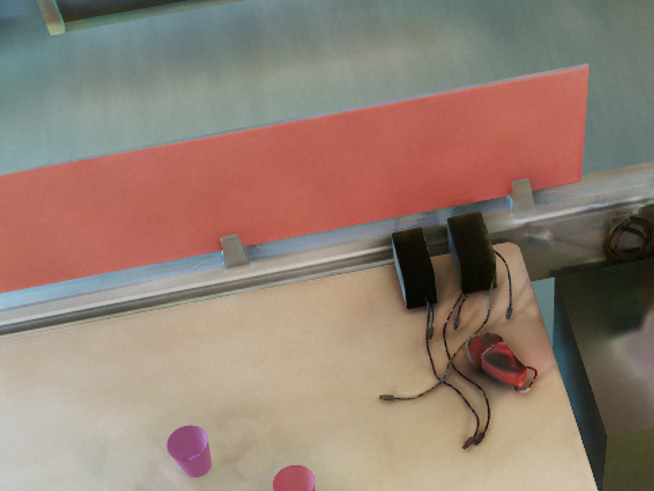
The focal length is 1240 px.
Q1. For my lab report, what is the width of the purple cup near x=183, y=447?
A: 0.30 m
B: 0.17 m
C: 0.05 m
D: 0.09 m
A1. D

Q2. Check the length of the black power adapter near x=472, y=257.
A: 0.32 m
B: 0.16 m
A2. B

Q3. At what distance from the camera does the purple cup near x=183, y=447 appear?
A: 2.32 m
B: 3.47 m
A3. A

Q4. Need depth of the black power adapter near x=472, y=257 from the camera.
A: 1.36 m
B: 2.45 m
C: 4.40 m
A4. B

